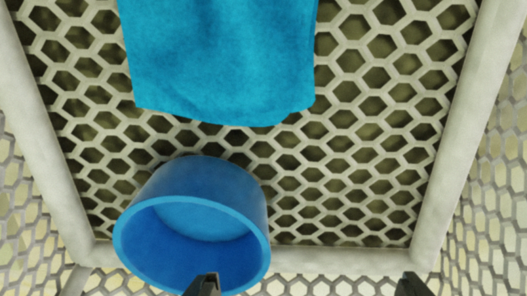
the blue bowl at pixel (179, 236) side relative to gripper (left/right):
left
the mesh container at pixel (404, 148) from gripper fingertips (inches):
8.7
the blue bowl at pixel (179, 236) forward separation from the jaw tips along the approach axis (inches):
7.5
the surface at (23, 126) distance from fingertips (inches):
10.4
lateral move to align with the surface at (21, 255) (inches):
left: 8.4
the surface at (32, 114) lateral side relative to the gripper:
left
